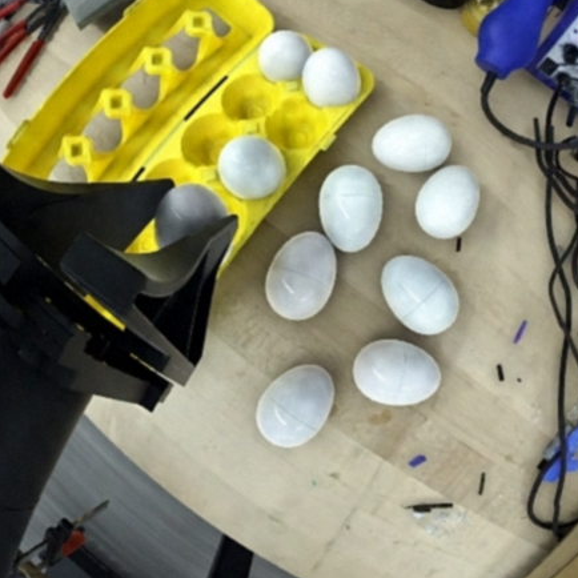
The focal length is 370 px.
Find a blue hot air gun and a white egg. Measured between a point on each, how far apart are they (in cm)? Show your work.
Blue hot air gun: pixel (509, 23), depth ~ 22.9 cm
White egg: pixel (396, 370), depth ~ 22.3 cm
Difference across the image ~ 28.4 cm
Depth difference = 22.9 - 22.3 = 0.6 cm
Total distance = sqrt(difference across the image**2 + depth difference**2) = sqrt(28.4**2 + 0.6**2) = 28.4 cm
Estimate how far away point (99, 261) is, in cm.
6.9
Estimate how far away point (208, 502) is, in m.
0.24
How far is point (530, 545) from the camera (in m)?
0.25
